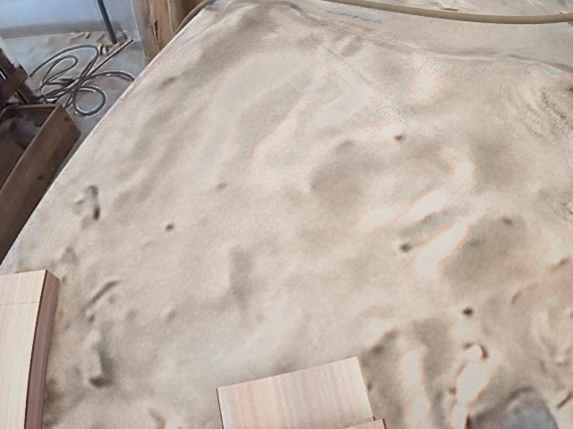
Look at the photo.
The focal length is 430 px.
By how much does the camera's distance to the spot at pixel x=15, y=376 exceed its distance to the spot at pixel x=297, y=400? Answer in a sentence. Along the optical axis, the spot at pixel x=15, y=376 is offset behind the spot at pixel x=297, y=400 by 0.043 m.
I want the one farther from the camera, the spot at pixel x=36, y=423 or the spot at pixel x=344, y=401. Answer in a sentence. Measured from the camera, the farther of the spot at pixel x=36, y=423 and the spot at pixel x=344, y=401 is the spot at pixel x=36, y=423.
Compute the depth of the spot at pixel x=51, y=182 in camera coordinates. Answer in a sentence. In this image, the depth of the spot at pixel x=51, y=182 is roughly 1.656 m.
